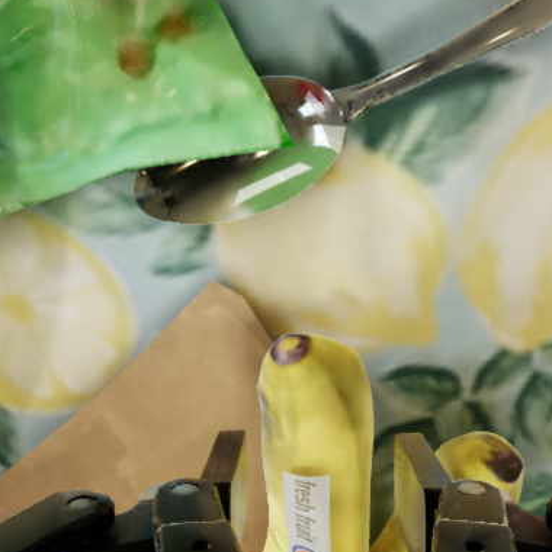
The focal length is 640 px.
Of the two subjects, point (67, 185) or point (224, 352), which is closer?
point (67, 185)

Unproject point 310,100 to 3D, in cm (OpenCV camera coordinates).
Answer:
(0.9, -4.8, 17.5)

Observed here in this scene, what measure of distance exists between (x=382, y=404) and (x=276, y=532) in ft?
0.183

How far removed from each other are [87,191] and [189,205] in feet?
0.110

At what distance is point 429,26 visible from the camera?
0.172m

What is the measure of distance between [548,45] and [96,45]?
121 millimetres

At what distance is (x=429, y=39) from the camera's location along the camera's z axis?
0.174 metres

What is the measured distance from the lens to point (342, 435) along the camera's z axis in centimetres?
18.3

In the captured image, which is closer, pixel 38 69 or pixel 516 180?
pixel 38 69

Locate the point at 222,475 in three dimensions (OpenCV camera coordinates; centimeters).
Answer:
(-1.1, 4.2, 13.6)

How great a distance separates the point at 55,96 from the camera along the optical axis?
0.166 meters

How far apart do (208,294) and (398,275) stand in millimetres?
61

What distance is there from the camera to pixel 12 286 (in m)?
0.212

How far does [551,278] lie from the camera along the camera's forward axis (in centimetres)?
20.2

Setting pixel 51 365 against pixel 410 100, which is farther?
pixel 51 365

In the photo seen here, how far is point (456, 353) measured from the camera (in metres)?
0.215

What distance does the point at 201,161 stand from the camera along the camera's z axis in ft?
0.615
